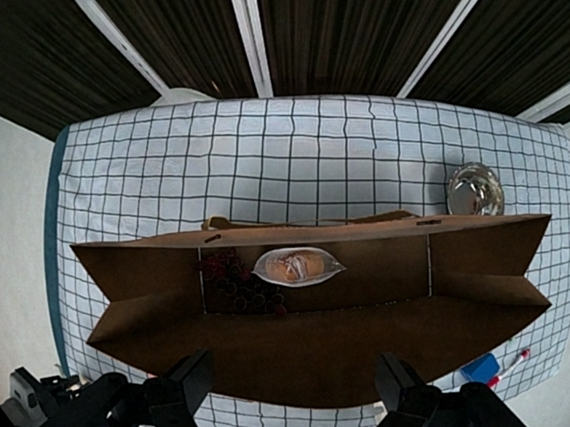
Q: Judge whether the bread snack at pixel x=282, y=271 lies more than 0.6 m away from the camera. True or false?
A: False.
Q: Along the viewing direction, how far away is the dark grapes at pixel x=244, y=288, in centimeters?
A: 39 cm.
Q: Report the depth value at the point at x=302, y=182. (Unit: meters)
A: 0.42 m.
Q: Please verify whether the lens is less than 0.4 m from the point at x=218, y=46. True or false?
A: False.
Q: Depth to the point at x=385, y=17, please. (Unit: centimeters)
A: 45 cm.
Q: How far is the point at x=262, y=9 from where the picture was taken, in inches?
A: 18 in.
